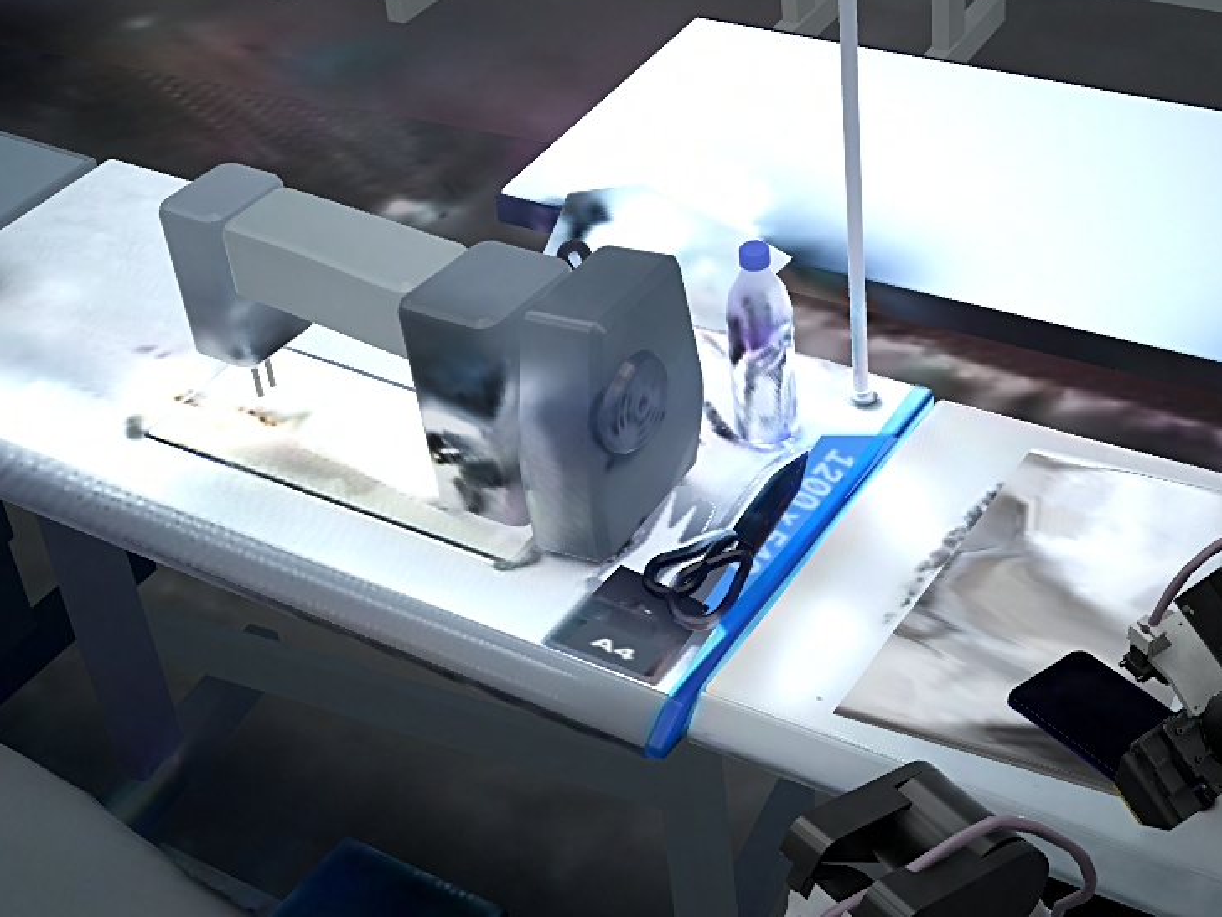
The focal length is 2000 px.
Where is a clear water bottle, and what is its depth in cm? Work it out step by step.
Position in the image: (766, 404)
Edges: (729, 357), (794, 353)
Size in the image = sqrt((794 - 729)^2 + (357 - 353)^2) = 65 px
True size: about 6.6 cm
Distance = focal length * true size / size in the image = 2000 * 6.6 / 65 = 203.1 cm
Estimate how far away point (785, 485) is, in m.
1.993
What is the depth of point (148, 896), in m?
1.989
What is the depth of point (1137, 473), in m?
1.979
